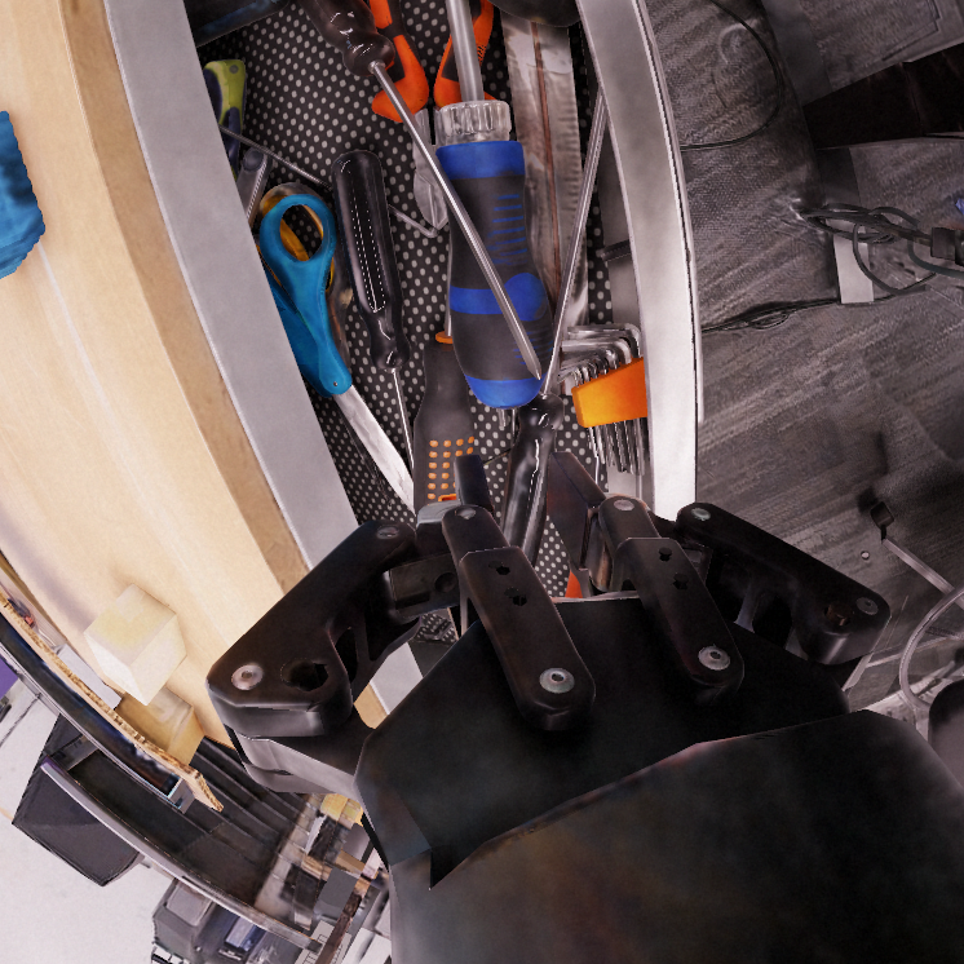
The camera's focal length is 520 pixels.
Q: How far in front of the end effector tip, along its axis, is the bright blue sponge located at (x=3, y=202)?
A: 16 millimetres.
Q: How far in front of the end effector tip, along its axis, is pixel (x=4, y=440)?
A: 114 millimetres.
Q: How far in front of the end effector tip, along its axis, is the long curved strip located at (x=166, y=725)?
A: 108 millimetres.
